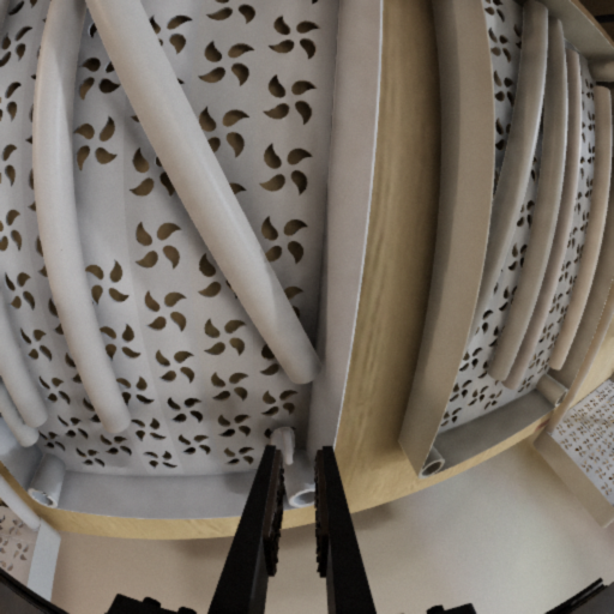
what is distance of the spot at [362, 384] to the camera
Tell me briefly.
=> I'd say 6.8 inches.
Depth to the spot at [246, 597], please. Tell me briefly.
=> Around 1.7 inches.
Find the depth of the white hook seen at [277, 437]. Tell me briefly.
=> It's about 6.2 inches away.
